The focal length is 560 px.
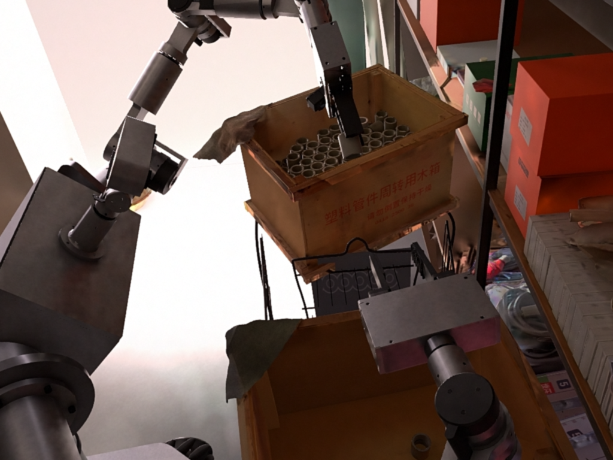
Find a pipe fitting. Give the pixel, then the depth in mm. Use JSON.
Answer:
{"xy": [352, 147], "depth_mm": 863}

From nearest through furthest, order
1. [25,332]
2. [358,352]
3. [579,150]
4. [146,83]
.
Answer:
[25,332] → [579,150] → [358,352] → [146,83]

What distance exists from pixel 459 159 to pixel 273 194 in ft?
3.603

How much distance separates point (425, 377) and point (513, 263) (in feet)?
2.252

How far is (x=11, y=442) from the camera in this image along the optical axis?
59.9 centimetres

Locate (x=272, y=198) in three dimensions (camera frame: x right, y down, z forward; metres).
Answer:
(-0.075, -0.068, 1.214)

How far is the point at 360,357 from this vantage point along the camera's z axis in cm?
94.8

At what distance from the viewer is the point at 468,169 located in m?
2.012

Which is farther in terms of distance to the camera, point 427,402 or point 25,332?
point 427,402

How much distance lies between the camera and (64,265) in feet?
2.481

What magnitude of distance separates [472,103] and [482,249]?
1.086 ft

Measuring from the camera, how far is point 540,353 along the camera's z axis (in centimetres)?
126.9

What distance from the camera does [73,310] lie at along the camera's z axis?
0.710 metres

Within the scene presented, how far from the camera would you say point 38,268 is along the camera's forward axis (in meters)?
0.721

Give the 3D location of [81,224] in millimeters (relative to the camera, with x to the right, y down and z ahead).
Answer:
(-312, -8, 779)

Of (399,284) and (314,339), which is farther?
(399,284)

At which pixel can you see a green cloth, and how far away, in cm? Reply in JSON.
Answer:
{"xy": [254, 341], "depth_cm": 85.0}

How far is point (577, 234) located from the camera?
0.841m

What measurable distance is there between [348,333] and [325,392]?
169 mm
